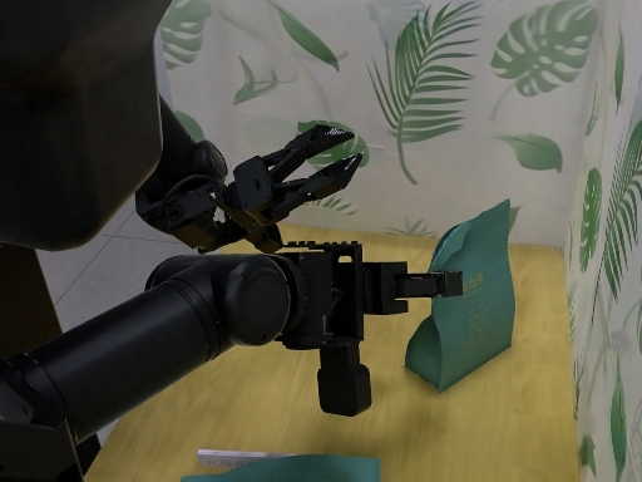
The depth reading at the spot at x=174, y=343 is 521 millimeters.
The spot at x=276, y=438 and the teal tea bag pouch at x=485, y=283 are 338 millimeters apart.
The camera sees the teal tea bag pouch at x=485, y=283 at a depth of 920 millimeters.
